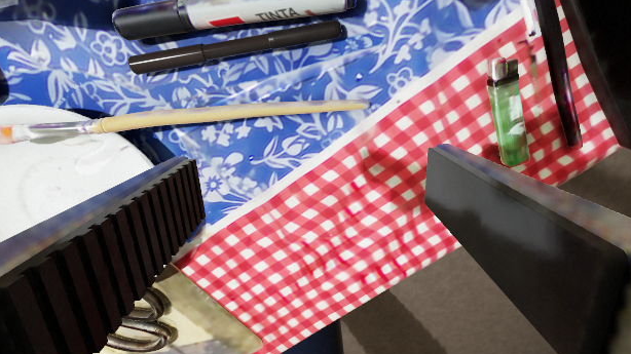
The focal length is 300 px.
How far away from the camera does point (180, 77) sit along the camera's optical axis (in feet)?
0.68

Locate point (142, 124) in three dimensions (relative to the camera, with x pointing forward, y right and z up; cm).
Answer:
(19.5, -11.0, 3.4)

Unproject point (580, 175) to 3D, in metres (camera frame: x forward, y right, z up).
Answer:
(1.061, 0.977, 0.004)

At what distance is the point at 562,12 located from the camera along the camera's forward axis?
194mm

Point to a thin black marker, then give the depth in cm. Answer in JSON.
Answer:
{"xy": [226, 50], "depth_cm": 19.2}

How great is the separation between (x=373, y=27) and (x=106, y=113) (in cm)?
19.4

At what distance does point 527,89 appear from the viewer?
21.3cm

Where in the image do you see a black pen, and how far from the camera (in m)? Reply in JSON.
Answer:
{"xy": [551, 38], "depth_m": 0.192}

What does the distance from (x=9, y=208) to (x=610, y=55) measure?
436 mm

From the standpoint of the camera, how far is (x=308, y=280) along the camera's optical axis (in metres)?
0.28

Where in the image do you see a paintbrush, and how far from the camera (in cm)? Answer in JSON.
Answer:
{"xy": [9, 132], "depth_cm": 18.7}

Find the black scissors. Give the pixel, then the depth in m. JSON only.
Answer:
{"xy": [146, 316], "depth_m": 0.273}

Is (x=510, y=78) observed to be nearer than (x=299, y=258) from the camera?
Yes

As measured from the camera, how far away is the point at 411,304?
127.8cm

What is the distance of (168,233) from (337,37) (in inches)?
6.48

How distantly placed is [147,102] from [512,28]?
0.841ft

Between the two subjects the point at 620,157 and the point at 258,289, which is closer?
the point at 258,289

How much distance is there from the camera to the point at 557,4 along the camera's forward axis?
0.631 ft

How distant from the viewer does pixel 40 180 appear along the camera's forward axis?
224mm

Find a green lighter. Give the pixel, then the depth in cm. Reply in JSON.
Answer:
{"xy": [498, 80], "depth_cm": 19.8}

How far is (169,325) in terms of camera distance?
290 millimetres

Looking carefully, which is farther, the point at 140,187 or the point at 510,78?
the point at 510,78

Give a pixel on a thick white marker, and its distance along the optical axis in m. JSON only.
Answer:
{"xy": [259, 1], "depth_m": 0.175}
